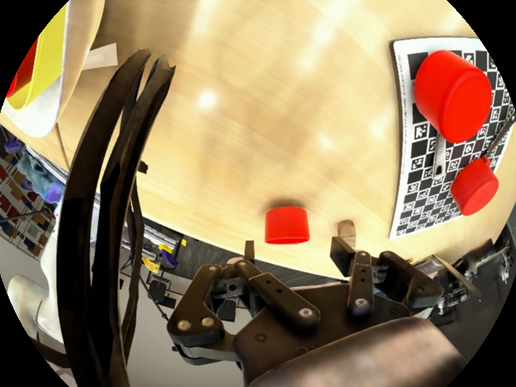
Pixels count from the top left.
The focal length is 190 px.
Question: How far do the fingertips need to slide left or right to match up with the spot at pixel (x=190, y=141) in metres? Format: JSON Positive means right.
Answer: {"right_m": -0.094}

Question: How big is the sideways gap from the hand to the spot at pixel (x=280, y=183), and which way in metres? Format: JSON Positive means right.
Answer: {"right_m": -0.008}

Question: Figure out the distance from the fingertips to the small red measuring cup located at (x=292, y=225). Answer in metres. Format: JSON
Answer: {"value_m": 0.028}

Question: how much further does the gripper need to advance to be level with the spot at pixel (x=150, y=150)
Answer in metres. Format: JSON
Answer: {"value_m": 0.023}

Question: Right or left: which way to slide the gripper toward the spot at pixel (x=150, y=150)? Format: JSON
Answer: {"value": "left"}

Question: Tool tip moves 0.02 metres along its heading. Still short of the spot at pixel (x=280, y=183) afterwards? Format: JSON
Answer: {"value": true}

